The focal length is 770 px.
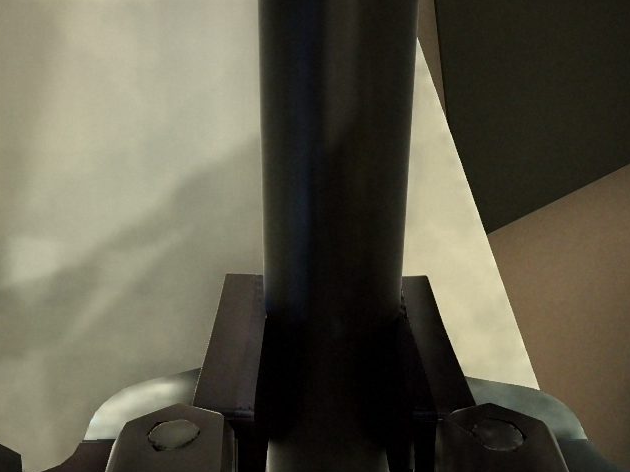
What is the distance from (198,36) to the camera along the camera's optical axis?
128 millimetres

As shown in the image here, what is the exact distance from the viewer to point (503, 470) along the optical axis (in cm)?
7.0

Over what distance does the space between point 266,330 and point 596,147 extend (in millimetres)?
1604

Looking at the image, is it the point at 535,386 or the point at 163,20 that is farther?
the point at 535,386

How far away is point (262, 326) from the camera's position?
0.101m

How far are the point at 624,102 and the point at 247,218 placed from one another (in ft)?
5.228

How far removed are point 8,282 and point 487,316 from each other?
0.108 m

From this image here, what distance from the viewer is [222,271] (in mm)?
146

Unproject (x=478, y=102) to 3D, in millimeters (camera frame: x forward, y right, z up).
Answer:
(1404, 298, 243)

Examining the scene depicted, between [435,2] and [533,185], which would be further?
[533,185]

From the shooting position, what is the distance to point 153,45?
0.412ft

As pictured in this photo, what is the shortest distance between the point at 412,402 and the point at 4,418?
8.4cm

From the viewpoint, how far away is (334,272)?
3.70 inches

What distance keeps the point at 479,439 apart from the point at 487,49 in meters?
1.376

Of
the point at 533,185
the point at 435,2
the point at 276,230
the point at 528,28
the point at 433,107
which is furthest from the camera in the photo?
the point at 533,185

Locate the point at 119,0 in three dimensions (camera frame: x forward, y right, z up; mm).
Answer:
(121, -31, 37)

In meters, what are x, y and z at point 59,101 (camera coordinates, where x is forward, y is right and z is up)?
(0.122, -0.040, 0.021)

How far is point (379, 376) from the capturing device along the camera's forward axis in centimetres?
10.3

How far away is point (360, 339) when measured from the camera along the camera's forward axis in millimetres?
99

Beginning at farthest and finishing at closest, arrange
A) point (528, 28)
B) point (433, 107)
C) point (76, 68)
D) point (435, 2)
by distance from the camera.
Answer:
point (528, 28), point (435, 2), point (433, 107), point (76, 68)

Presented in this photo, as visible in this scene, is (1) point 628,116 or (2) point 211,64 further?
(1) point 628,116

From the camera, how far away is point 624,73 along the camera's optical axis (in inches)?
60.94
